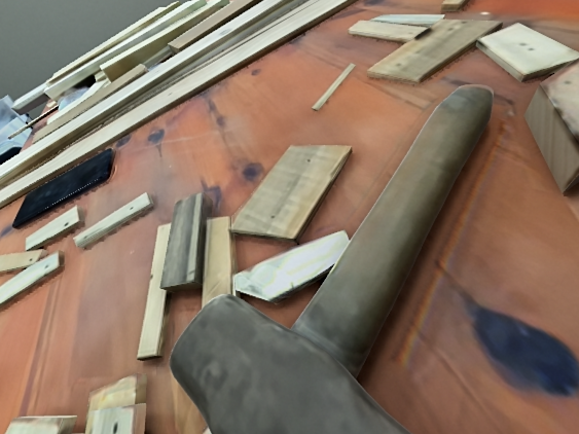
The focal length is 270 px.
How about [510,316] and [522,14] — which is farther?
[522,14]

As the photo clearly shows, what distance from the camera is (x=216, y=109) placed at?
35.0 cm

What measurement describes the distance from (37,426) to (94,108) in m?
0.488

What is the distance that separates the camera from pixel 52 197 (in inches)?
12.40

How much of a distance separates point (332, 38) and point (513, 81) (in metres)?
0.231

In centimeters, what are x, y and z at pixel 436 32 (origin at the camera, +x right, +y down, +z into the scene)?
(14.7, -19.5, 29.4)

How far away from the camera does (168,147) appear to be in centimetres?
32.7

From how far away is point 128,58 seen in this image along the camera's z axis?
19.03 inches

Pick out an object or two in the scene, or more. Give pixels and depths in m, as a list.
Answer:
- black phone [84,176]: 0.325 m
- tan strip [225,259]: 0.194 m

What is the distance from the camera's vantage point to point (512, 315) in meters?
0.149

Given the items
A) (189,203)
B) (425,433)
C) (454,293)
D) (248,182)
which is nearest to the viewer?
(425,433)

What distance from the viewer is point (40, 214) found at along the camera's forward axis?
0.306 m

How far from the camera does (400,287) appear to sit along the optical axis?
14.6 centimetres

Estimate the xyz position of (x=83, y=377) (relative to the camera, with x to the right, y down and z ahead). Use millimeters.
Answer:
(-150, 114, 175)

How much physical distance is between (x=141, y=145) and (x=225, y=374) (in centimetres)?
34.9

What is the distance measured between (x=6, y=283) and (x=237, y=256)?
0.859 ft

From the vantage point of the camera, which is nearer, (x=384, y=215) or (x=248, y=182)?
(x=384, y=215)

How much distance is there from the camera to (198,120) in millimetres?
345
